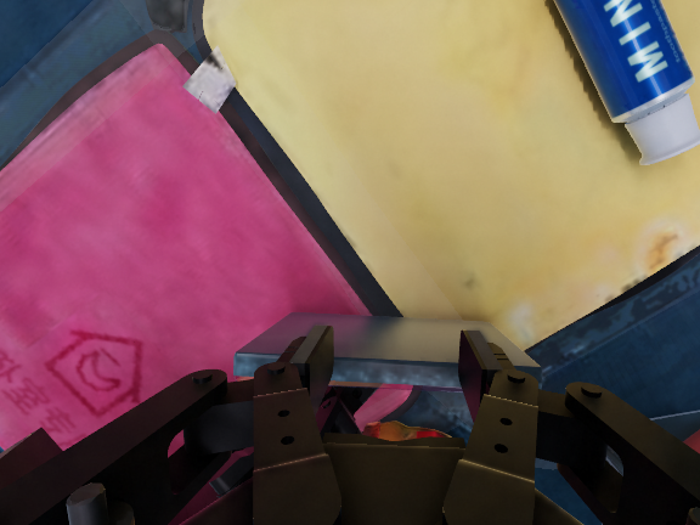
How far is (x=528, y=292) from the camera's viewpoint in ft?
0.724

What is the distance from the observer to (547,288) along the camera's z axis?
8.59 inches

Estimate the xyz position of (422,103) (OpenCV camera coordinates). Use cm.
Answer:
(4.3, -9.2, 20.8)

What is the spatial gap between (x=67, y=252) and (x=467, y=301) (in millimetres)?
263

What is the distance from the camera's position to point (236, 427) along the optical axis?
103 mm

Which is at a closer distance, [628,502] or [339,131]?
[628,502]

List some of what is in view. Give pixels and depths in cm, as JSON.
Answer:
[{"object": "toothpaste tube", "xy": [605, 41], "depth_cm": 16.1}]

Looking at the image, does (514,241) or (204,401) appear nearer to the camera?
(204,401)

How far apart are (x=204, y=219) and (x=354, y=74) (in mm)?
128

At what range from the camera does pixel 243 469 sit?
172 mm

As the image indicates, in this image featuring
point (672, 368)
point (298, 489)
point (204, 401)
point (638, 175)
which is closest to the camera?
point (298, 489)

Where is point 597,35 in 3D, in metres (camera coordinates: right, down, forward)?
(0.120, -0.110, 0.162)

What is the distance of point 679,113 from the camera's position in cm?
15.7

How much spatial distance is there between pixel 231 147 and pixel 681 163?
26.8 centimetres

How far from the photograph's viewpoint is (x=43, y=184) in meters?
0.254

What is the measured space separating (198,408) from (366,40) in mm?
202

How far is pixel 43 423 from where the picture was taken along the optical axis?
0.292 m

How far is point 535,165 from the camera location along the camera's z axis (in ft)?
0.672
